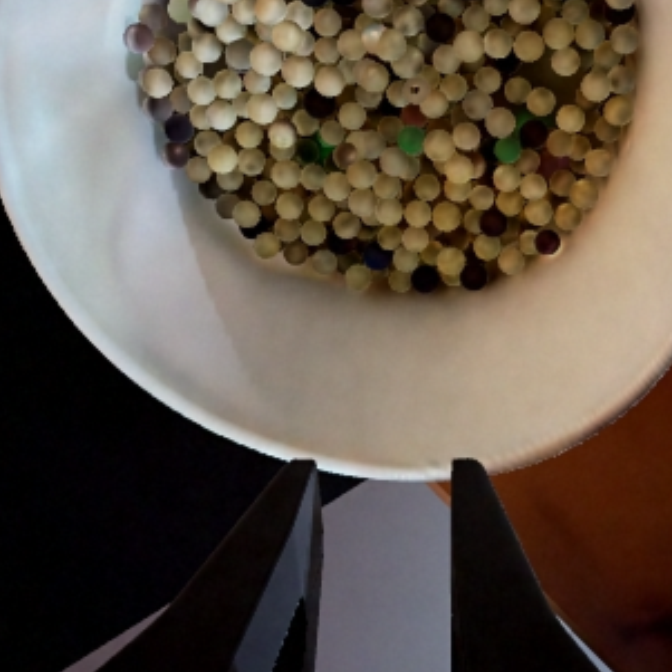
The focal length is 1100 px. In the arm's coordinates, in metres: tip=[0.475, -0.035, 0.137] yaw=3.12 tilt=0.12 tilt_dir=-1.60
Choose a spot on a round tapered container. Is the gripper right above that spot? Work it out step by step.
Round tapered container: pixel (588, 45)
Where the gripper would land: (417, 152)
Gap right in the image: about 0.033 m
Gap up in the image: about 0.024 m
Image right, in the arm's axes = (cos(yaw), sin(yaw)) = (cos(3.12), sin(3.12)) = (-1.000, 0.022)
Image up, in the arm's axes = (-sin(yaw), cos(yaw)) = (-0.022, -1.000)
Move = gap right * image right + gap up * image up = 0.033 * (-1.000, 0.022) + 0.024 * (-0.022, -1.000) = (-0.034, -0.023) m
Target = tip + move = (0.475, -0.035) + (-0.034, -0.023) = (0.441, -0.058) m
Length of the move = sqrt((-0.034)^2 + (-0.023)^2) = 0.041 m
Lined up (within 0.02 m)? 0.041 >= 0.02, so no
